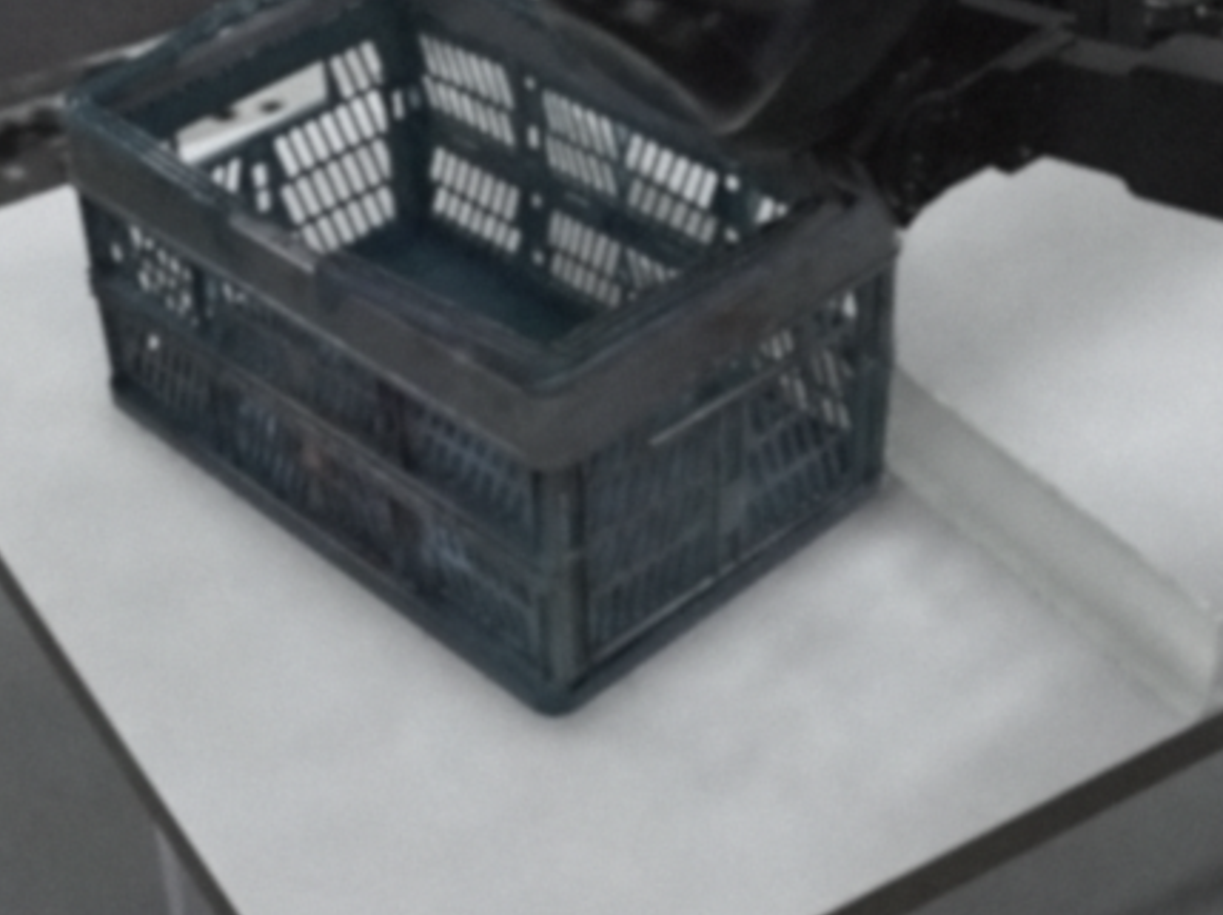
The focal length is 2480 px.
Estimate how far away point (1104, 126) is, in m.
0.799
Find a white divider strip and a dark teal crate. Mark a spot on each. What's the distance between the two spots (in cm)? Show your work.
White divider strip: pixel (965, 466), depth ≈ 102.1 cm
Dark teal crate: pixel (406, 434), depth ≈ 95.3 cm
Offset across the image ≈ 23.3 cm
Depth offset = 102.1 − 95.3 = 6.8 cm
Total distance = √(offset across the image² + depth offset²) = √(23.3² + 6.8²) = 24.3 cm
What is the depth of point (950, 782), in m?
0.911
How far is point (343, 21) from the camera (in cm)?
113.6
